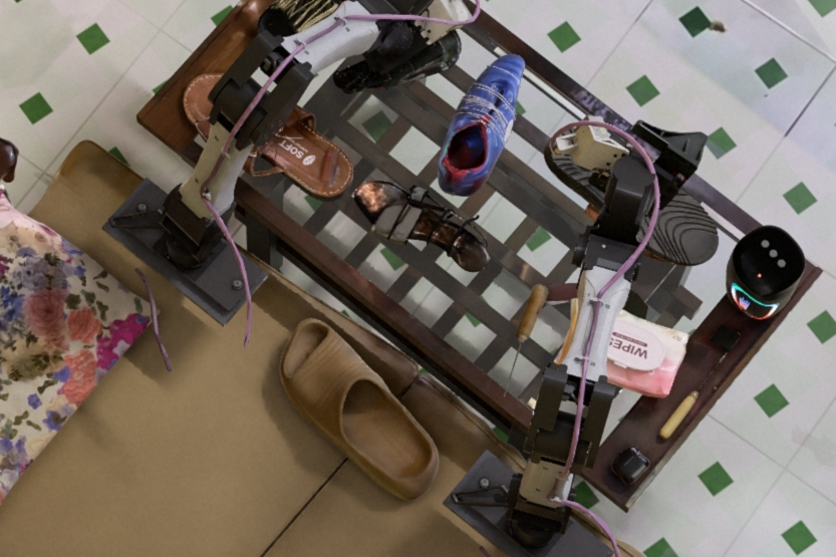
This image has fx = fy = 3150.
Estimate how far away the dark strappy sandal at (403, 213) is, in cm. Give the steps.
Physical size ≈ 20.7 cm
Opposite edges: (354, 194), (487, 245)
Size in the image = √((487 - 354)² + (245 - 194)²) = 142 px
Distance = focal length × physical size / size in the image = 3150 × 20.7 / 142 = 459.2 cm
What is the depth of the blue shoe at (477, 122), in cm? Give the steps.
Physical size ≈ 8.4 cm
Opposite edges: (453, 114), (509, 133)
Size in the image = √((509 - 453)² + (133 - 114)²) = 59 px
Distance = focal length × physical size / size in the image = 3150 × 8.4 / 59 = 448.5 cm
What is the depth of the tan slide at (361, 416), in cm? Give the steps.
Physical size ≈ 28.6 cm
Opposite edges: (288, 342), (430, 485)
Size in the image = √((430 - 288)² + (485 - 342)²) = 202 px
Distance = focal length × physical size / size in the image = 3150 × 28.6 / 202 = 446.0 cm
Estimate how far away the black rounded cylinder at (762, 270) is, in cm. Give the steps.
Physical size ≈ 10.3 cm
Opposite edges: (730, 254), (795, 287)
Size in the image = √((795 - 730)² + (287 - 254)²) = 73 px
Distance = focal length × physical size / size in the image = 3150 × 10.3 / 73 = 444.5 cm
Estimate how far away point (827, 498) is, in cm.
480.0
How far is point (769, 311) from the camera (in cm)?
438.5
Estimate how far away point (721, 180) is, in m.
4.962
